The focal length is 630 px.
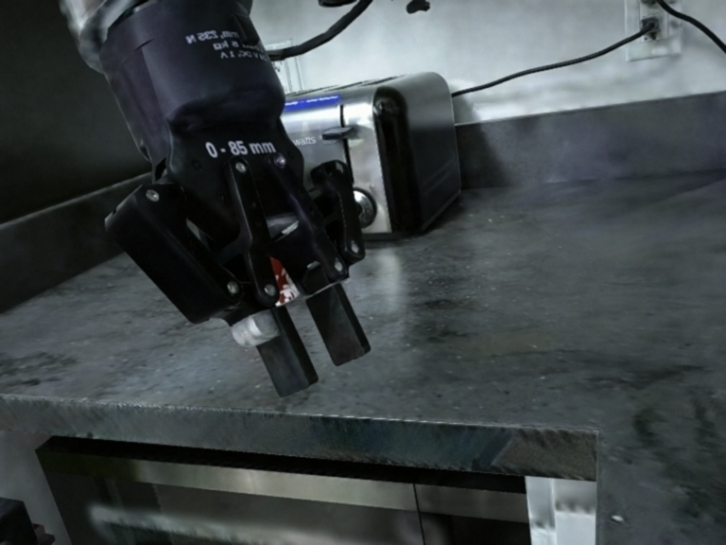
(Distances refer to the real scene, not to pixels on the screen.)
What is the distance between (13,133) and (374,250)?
520mm

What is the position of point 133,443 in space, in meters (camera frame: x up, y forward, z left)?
(-0.206, 0.758, 0.276)

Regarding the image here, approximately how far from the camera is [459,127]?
3.116ft

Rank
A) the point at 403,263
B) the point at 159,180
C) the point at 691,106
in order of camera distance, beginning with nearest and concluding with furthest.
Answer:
1. the point at 159,180
2. the point at 403,263
3. the point at 691,106

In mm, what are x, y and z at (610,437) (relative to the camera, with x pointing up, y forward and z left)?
(-93, 355, -140)

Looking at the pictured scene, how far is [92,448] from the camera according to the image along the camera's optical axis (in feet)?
2.51

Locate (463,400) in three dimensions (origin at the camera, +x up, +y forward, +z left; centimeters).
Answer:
(-8.5, 41.7, -6.7)

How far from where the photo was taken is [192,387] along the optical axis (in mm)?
502

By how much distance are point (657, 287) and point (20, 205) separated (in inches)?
31.23

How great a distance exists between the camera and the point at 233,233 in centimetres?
27.9

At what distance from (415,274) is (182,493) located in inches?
14.38

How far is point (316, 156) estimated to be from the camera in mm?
778

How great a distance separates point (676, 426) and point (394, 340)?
226 mm

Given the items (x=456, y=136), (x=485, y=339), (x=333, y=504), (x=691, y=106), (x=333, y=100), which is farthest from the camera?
(x=456, y=136)

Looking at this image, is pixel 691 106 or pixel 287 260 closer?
pixel 287 260

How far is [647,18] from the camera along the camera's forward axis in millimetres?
813

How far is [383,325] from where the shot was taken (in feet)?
1.81

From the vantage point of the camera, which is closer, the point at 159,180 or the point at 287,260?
the point at 159,180

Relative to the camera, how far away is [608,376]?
16.34 inches

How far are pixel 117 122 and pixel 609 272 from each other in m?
0.81

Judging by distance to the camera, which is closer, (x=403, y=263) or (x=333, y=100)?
(x=403, y=263)

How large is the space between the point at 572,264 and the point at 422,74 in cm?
38.2

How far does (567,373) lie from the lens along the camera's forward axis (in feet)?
1.40
